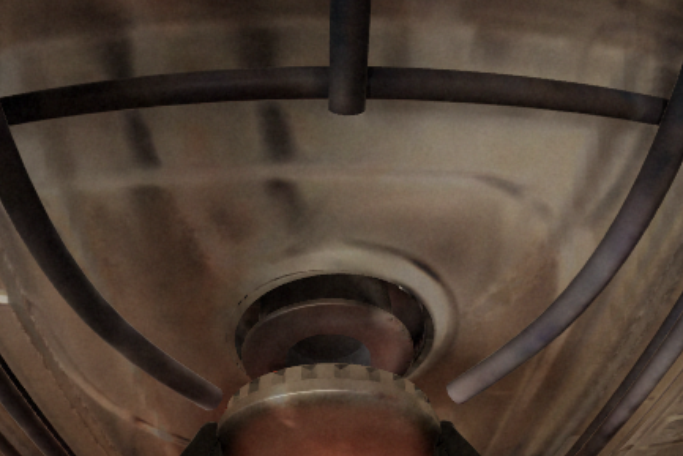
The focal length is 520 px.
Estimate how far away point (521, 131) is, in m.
0.107
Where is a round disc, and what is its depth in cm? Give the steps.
Position in the image: (382, 422)
Edges: (218, 428), (441, 428)
Apparent size = 441 - 218 = 223 px
True size ~ 5.4 cm
Depth = focal length * true size / apparent size = 520 * 5.4 / 223 = 12.6 cm
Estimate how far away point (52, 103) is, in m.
0.062
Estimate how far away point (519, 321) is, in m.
0.157
